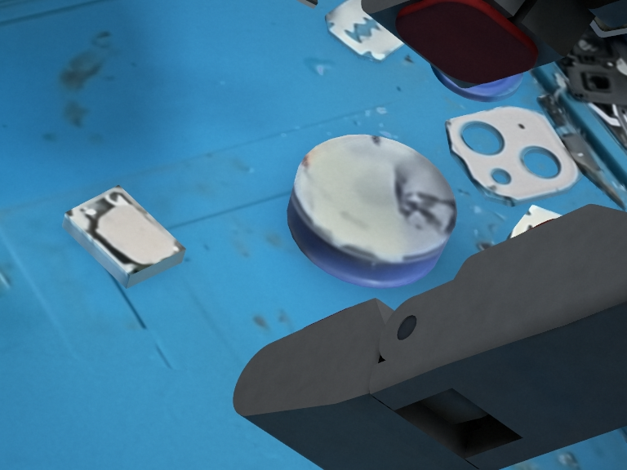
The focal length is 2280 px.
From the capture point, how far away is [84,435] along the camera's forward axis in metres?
0.578

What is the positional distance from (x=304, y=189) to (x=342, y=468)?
0.139 meters

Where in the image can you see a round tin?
[358,214]

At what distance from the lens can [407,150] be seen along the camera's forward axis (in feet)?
2.146

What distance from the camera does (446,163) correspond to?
67.6cm

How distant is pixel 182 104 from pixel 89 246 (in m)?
0.067

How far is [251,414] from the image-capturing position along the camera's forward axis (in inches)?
19.76

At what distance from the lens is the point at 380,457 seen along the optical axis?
1.631ft

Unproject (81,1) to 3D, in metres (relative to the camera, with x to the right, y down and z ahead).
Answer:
(-0.070, -0.070, 0.684)

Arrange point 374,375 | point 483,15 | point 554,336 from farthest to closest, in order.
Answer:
point 483,15, point 374,375, point 554,336

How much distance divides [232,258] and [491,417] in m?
0.162

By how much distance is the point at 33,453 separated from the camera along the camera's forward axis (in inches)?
22.47

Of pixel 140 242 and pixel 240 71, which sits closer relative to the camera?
pixel 140 242

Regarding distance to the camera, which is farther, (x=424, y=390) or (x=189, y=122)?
(x=189, y=122)

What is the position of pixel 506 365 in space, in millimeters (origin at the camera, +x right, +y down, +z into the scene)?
(38, 26, 450)

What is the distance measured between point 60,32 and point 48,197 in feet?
0.218

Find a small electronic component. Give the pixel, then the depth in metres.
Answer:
[122,242], 0.617 metres

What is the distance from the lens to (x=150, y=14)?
68.7cm

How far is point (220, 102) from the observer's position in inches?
26.36
